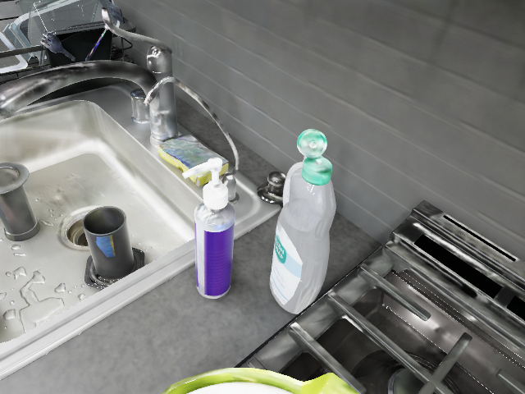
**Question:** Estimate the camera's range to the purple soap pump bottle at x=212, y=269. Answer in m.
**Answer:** Approximately 0.501 metres

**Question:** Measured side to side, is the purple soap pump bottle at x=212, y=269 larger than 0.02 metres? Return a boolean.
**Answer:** True

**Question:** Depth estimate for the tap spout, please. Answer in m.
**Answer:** Approximately 0.554 metres

